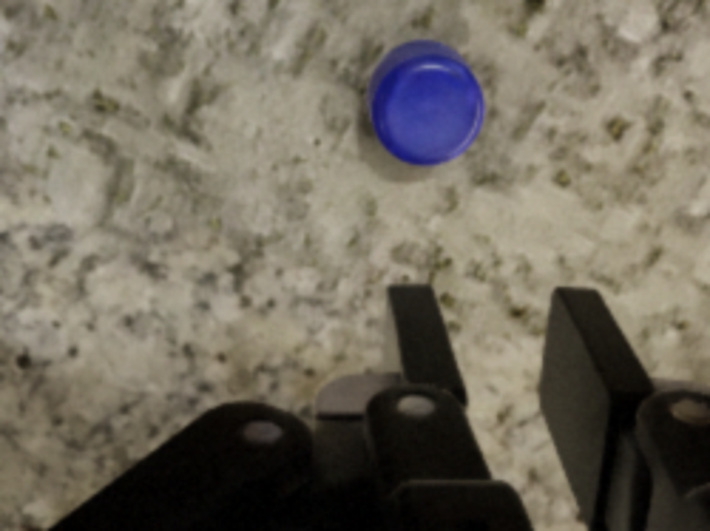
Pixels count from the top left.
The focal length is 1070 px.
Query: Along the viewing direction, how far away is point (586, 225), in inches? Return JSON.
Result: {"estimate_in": 12.7}
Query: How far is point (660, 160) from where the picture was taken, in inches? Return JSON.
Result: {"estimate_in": 12.5}
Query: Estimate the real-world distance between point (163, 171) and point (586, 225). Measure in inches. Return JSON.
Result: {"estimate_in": 5.0}
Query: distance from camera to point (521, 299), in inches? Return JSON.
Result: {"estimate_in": 13.0}
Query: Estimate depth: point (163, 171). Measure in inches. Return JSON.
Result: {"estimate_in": 12.2}
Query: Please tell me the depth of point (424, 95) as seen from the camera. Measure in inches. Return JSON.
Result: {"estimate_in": 11.1}
